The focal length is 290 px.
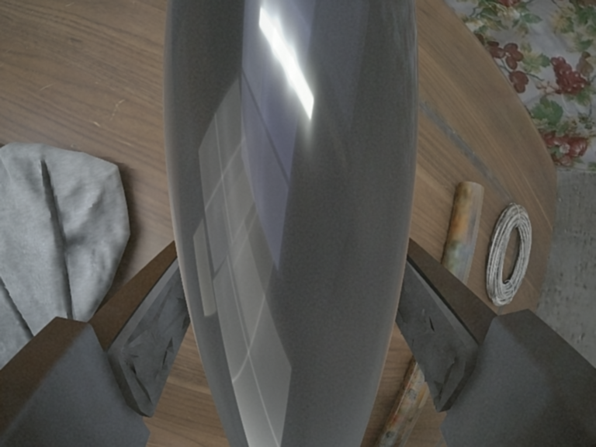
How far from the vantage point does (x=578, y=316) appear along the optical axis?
38.8 centimetres

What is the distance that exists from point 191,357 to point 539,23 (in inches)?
26.83

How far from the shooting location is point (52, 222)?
0.431ft

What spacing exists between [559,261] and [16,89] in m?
0.956

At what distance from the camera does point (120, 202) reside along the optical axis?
0.550 ft

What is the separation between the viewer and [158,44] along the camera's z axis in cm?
18.7

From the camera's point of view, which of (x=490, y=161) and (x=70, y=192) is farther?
(x=490, y=161)

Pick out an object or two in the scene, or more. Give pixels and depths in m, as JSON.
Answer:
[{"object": "long mottled tube", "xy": [455, 261], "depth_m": 0.292}, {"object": "coiled cord", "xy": [493, 271], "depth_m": 0.347}]

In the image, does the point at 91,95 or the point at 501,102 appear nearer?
the point at 91,95

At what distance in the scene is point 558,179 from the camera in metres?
0.551

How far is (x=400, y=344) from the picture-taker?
297mm

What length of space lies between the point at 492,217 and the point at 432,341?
434mm

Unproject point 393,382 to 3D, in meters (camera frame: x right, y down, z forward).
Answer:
(0.116, 0.192, 0.297)

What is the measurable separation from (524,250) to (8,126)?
2.310ft

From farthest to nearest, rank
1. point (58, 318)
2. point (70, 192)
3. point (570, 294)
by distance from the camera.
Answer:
1. point (570, 294)
2. point (70, 192)
3. point (58, 318)

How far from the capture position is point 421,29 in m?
0.309

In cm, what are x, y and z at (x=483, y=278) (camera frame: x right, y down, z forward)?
(28.3, 8.3, 36.7)

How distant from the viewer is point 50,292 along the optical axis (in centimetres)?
12.6
